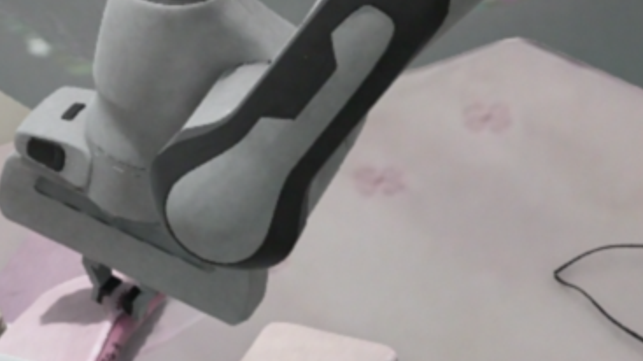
From the viewpoint of this photo, the surface at (58,6) is 3.23 metres away.
The surface at (130,158) sits 1.39 metres from the camera.
In this photo, of the surface at (27,274) and the surface at (179,218), the more distant one is the surface at (27,274).
distance from the surface at (191,48) to the surface at (179,218) is roughly 0.12 metres
The surface at (412,191) and the surface at (49,155) are 0.58 metres apart.
The picture puts the surface at (412,191) at a depth of 1.95 metres.
